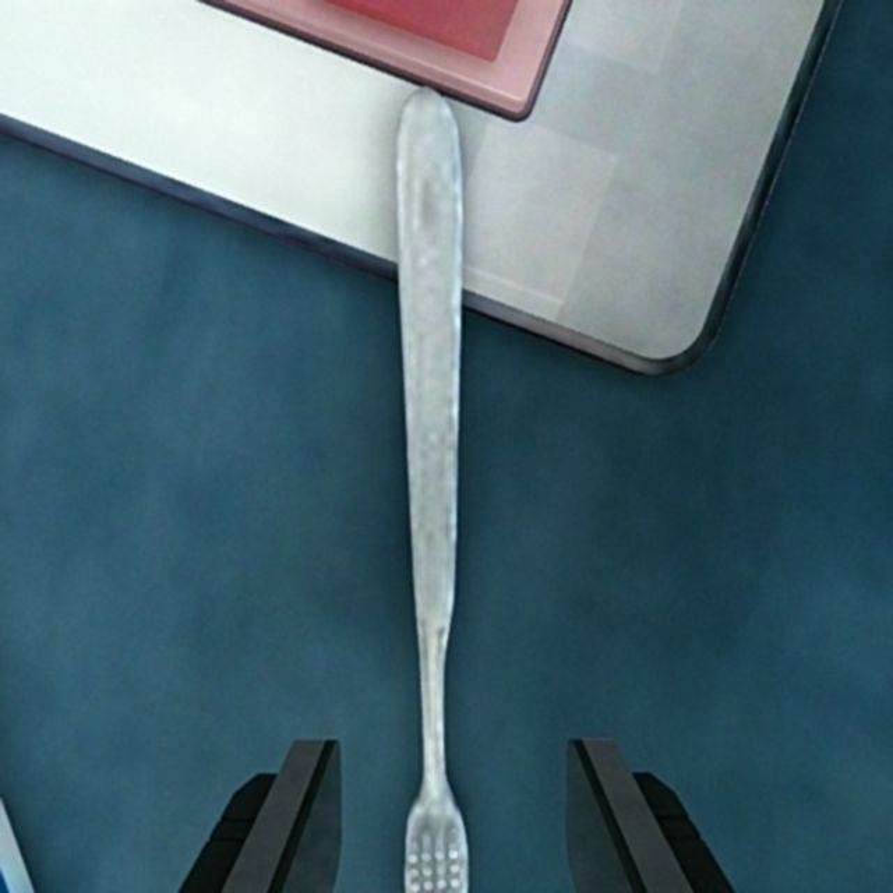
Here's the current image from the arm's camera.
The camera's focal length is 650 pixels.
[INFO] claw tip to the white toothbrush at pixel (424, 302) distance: 0.098 meters.
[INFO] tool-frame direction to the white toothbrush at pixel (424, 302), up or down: Up.
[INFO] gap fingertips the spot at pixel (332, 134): 0.138 meters.
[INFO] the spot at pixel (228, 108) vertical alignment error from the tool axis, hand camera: Up 0.129 meters.
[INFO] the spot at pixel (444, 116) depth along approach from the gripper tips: 0.047 meters.
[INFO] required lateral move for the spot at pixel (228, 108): Left.
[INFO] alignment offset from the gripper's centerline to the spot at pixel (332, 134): Left 0.027 meters / up 0.124 meters.
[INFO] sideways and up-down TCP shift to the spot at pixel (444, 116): Left 0.002 meters / up 0.125 meters.
